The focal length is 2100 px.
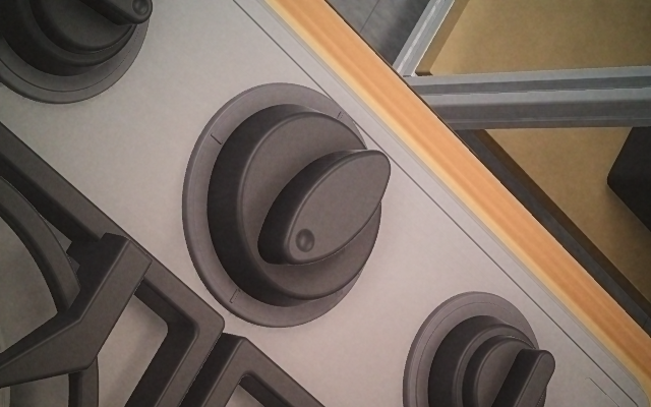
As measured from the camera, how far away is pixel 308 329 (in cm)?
50.8

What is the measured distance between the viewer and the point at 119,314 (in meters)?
0.450

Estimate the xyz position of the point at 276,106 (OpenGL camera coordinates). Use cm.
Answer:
(-1.2, 2.3, -49.5)

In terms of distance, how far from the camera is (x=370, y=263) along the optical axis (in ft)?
1.706

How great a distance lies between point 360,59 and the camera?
0.533m

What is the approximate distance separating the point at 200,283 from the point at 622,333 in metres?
0.158

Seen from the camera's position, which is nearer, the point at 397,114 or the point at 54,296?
the point at 54,296

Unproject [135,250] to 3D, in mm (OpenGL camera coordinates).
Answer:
(-41, -10, -453)

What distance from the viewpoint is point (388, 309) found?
0.524 metres

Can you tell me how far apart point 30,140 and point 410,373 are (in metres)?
0.124

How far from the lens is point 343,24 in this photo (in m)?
0.529

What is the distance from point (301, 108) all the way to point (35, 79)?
0.070 metres

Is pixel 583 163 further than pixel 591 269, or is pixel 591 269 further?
pixel 591 269

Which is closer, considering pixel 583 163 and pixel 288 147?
pixel 288 147

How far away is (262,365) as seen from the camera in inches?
19.15

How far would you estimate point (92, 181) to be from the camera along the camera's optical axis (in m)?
0.468

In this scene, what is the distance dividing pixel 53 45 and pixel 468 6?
61.0 centimetres
